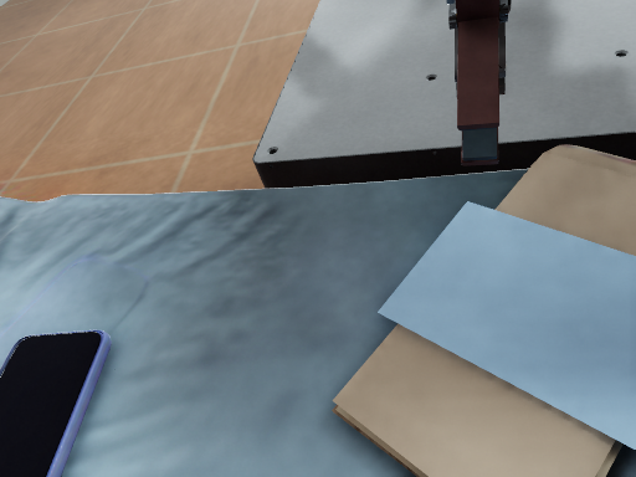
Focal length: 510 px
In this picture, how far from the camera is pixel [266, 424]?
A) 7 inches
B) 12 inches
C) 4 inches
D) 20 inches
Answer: B) 12 inches
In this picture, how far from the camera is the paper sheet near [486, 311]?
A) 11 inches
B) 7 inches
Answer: A) 11 inches
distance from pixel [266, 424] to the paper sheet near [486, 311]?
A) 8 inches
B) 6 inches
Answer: B) 6 inches
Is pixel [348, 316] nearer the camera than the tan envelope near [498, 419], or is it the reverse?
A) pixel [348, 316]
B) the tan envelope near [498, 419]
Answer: B) the tan envelope near [498, 419]
